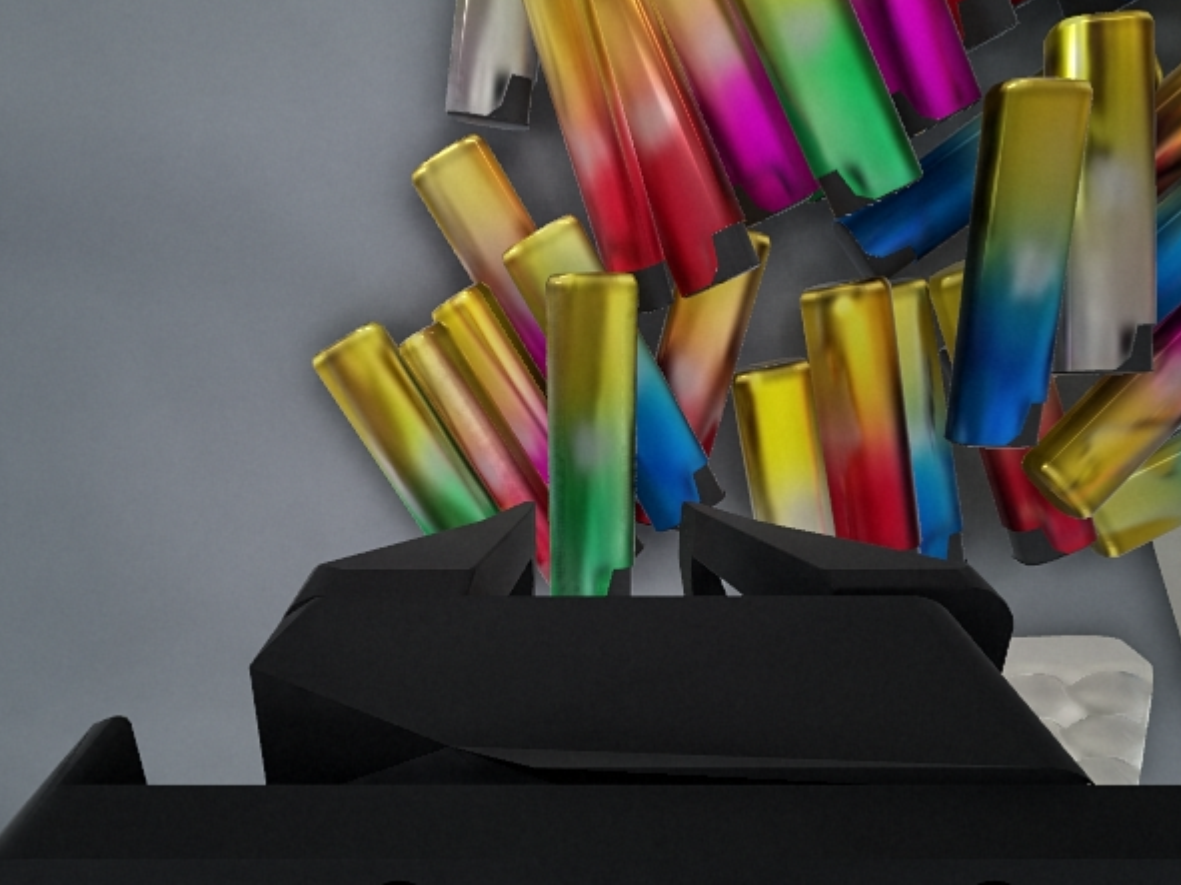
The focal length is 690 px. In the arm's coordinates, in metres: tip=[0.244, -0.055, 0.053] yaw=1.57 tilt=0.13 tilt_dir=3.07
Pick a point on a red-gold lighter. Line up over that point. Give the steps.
Red-gold lighter: pixel (862, 470)
Where the gripper would land: (605, 512)
Gap right in the picture ≈ 0.067 m
Gap up in the picture ≈ 0.006 m
Picture right, in the arm's axes = (cos(yaw), sin(yaw)) = (cos(1.57), sin(1.57)) = (0.001, 1.000)
Picture up, in the arm's axes = (-sin(yaw), cos(yaw)) = (-1.000, 0.001)
Move = gap right × picture right + gap up × picture up = 0.067 × (0.001, 1.000) + 0.006 × (-1.000, 0.001) = (-0.006, 0.067) m
Target = tip + move = (0.244, -0.055) + (-0.006, 0.067) = (0.238, 0.012) m
Distance to move = √((-0.006)² + 0.067²) = 0.067 m
Lined up before the move (within 0.02 m)? 0.067 ≥ 0.02, so no
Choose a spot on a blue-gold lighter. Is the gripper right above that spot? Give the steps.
Blue-gold lighter: pixel (1016, 308)
Where the gripper would land: (605, 512)
Gap right in the picture ≈ 0.092 m
Gap up in the picture ≈ 0.047 m
Picture right, in the arm's axes = (cos(yaw), sin(yaw)) = (cos(1.57), sin(1.57)) = (0.001, 1.000)
Picture up, in the arm's axes = (-sin(yaw), cos(yaw)) = (-1.000, 0.001)
Move = gap right × picture right + gap up × picture up = 0.092 × (0.001, 1.000) + 0.047 × (-1.000, 0.001) = (-0.047, 0.092) m
Target = tip + move = (0.244, -0.055) + (-0.047, 0.092) = (0.197, 0.037) m
Distance to move = √((-0.047)² + 0.092²) = 0.103 m
Lined up (within 0.02 m)? 0.103 ≥ 0.02, so no
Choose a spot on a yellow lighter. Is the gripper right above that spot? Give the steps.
Yellow lighter: pixel (770, 408)
Where the gripper would land: (605, 512)
Gap right in the picture ≈ 0.044 m
Gap up in the picture ≈ 0.021 m
Picture right, in the arm's axes = (cos(yaw), sin(yaw)) = (cos(1.57), sin(1.57)) = (0.001, 1.000)
Picture up, in the arm's axes = (-sin(yaw), cos(yaw)) = (-1.000, 0.001)
Move = gap right × picture right + gap up × picture up = 0.044 × (0.001, 1.000) + 0.021 × (-1.000, 0.001) = (-0.021, 0.044) m
Target = tip + move = (0.244, -0.055) + (-0.021, 0.044) = (0.223, -0.011) m
Distance to move = √((-0.021)² + 0.044²) = 0.049 m
Lined up (within 0.02 m)? 0.049 ≥ 0.02, so no
